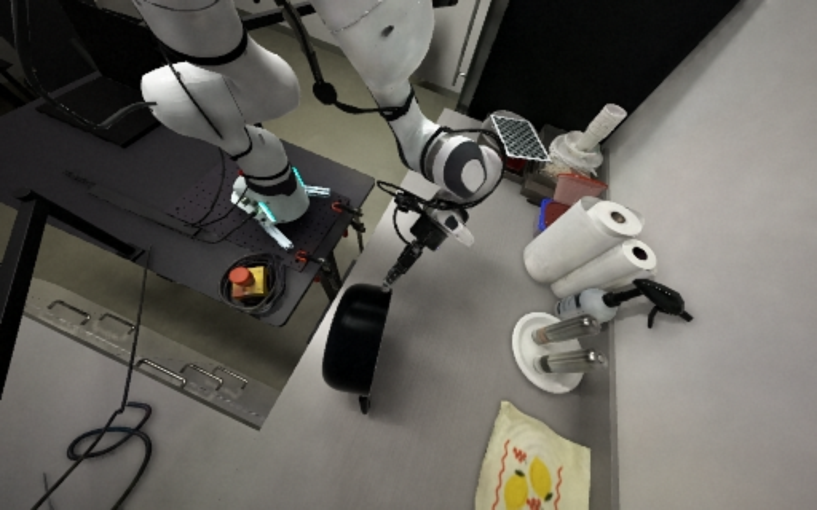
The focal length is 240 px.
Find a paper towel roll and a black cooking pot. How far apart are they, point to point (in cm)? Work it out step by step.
Paper towel roll: at (573, 241), depth ≈ 69.6 cm
Black cooking pot: at (358, 348), depth ≈ 45.8 cm
Offset in the image plane ≈ 60.3 cm
Depth offset = 69.6 - 45.8 = 23.8 cm
Total distance = √(offset in the image plane² + depth offset²) = √(60.3² + 23.8²) = 64.8 cm
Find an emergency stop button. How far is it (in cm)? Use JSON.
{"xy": [251, 286], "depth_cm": 62.8}
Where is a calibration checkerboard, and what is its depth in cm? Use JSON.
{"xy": [522, 139], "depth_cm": 106.3}
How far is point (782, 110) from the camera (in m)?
0.54
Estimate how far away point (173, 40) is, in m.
0.32
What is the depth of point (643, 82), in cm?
95.4
